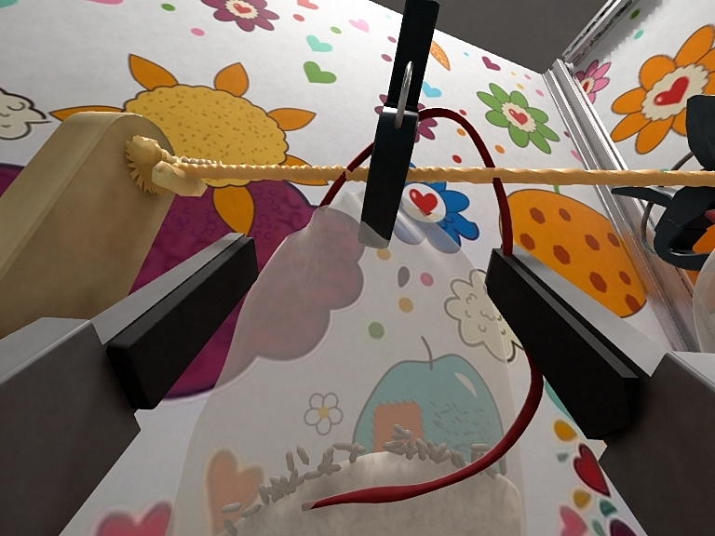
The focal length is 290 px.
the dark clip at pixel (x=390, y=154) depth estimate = 61 mm
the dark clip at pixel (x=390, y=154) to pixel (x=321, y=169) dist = 22 mm
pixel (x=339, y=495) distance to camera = 71 mm
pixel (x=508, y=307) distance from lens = 66 mm
